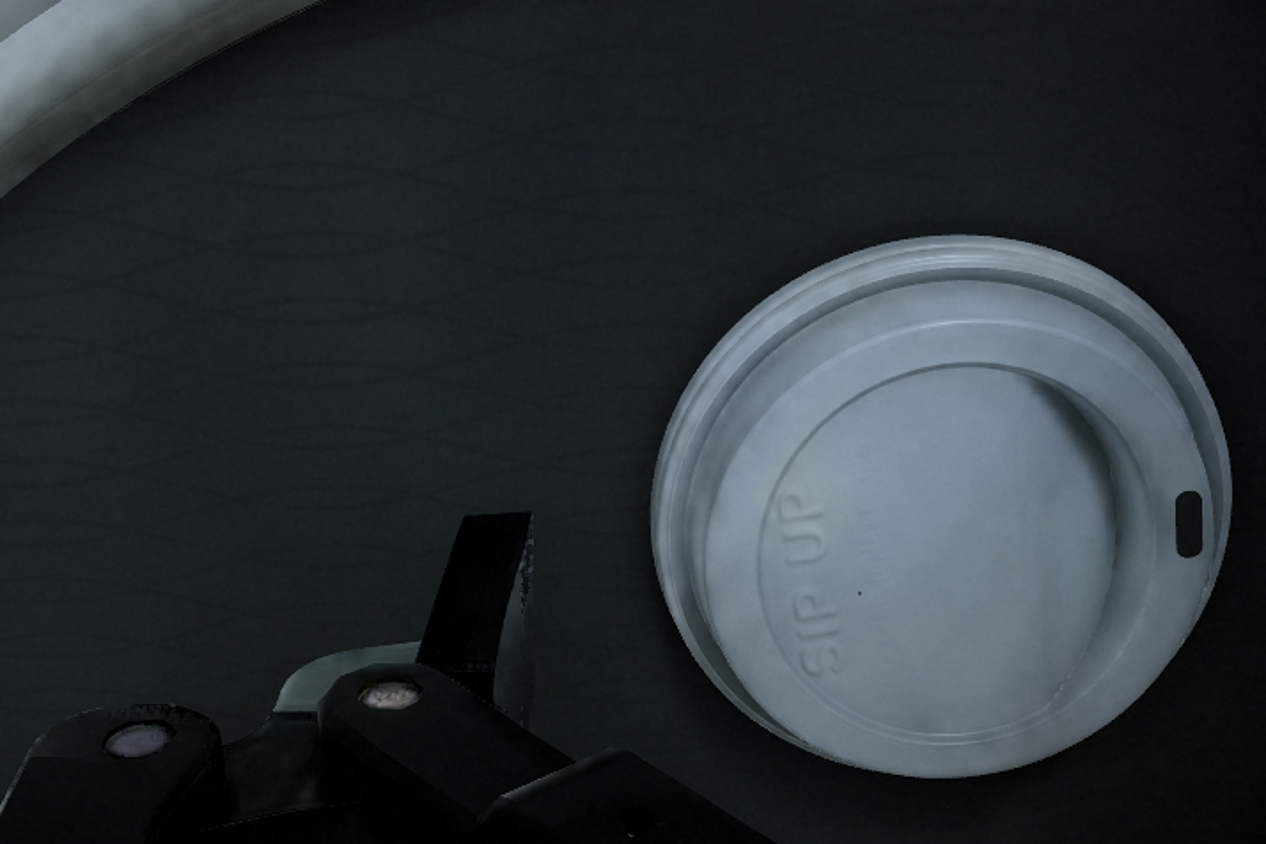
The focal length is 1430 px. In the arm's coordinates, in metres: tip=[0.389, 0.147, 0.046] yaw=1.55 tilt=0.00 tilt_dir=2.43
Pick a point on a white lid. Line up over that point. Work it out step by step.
White lid: pixel (944, 520)
Going straight down, the gripper lands at: (846, 433)
Error right in the picture ≈ 0.015 m
Error up in the picture ≈ -0.014 m
Picture right, in the arm's axes = (cos(yaw), sin(yaw)) = (cos(1.55), sin(1.55)) = (0.021, 1.000)
Picture up, in the arm's axes = (-sin(yaw), cos(yaw)) = (-1.000, 0.021)
Move = error right * picture right + error up * picture up = 0.015 * (0.021, 1.000) + (-0.014) * (-1.000, 0.021) = (0.014, 0.015) m
Goal = tip + move = (0.389, 0.147) + (0.014, 0.015) = (0.403, 0.162) m
Distance to move = sqrt(0.014^2 + 0.015^2) = 0.021 m
Lined up before the move (within 0.02 m)? 0.021 >= 0.02, so no
